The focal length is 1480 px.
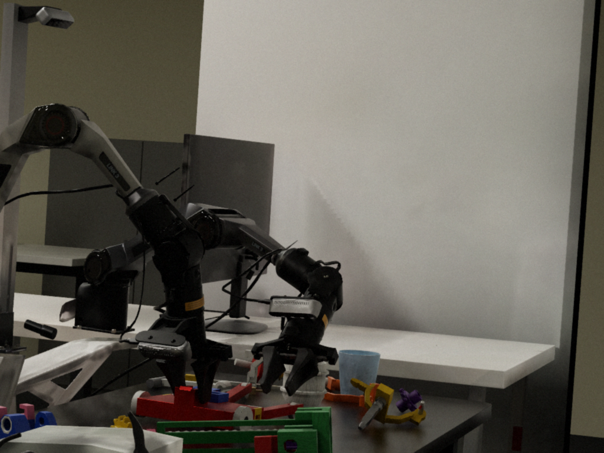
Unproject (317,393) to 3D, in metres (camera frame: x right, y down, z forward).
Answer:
(0.026, 0.281, 2.499)

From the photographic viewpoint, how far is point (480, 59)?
11.094 feet

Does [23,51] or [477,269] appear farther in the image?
[477,269]

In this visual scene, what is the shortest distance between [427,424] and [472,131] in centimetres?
113.7

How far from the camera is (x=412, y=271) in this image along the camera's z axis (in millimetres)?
3432

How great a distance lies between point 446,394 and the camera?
11.190 feet

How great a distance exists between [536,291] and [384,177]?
436 millimetres

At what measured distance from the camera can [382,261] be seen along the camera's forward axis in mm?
3452

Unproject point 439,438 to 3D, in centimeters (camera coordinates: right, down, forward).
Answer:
(21.2, 32.8, 229.3)

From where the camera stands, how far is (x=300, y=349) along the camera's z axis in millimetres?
2313

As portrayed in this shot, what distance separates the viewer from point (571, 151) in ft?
10.905

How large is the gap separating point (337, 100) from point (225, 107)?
0.278 metres

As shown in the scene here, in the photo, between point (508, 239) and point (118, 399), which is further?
point (508, 239)

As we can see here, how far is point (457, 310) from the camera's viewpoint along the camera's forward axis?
340.2 cm

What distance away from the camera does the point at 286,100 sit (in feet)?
11.537

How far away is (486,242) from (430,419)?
984 millimetres
